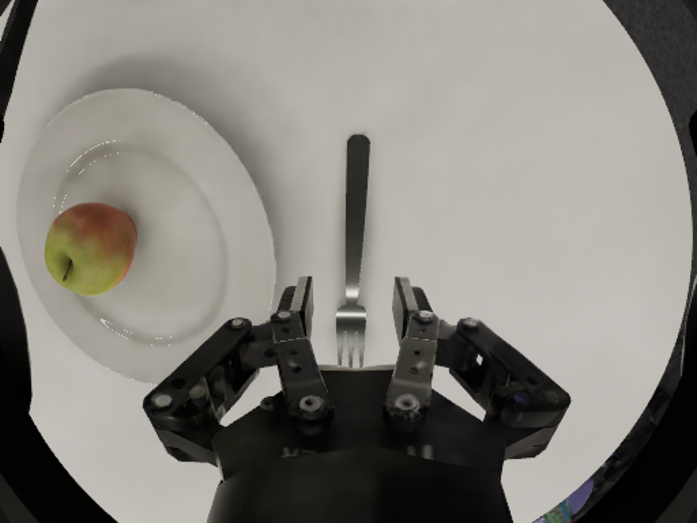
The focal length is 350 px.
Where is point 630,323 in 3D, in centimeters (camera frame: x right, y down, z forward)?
(32.4, 7.1, 30.5)

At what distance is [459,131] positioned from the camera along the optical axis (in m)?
0.23

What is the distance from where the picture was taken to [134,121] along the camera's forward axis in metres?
0.20

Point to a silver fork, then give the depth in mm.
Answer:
[357, 319], 285 mm

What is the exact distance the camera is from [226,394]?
4.65 inches

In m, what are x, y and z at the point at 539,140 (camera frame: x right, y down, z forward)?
(0.147, -0.093, 0.231)

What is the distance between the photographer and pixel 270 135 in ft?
0.75

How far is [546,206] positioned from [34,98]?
45.6 centimetres

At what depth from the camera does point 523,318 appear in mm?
293

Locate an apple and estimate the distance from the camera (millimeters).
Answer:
[100, 240], 187 millimeters

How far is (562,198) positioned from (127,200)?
13.73 inches

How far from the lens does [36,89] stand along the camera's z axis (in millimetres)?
195

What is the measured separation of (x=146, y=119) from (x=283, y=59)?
0.334ft

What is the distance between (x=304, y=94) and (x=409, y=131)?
0.08 metres

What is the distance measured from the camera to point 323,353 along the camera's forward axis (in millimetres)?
301

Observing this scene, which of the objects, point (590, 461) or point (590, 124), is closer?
point (590, 124)

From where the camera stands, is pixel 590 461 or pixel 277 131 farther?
pixel 590 461

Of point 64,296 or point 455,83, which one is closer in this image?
point 455,83

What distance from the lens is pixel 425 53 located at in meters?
0.21
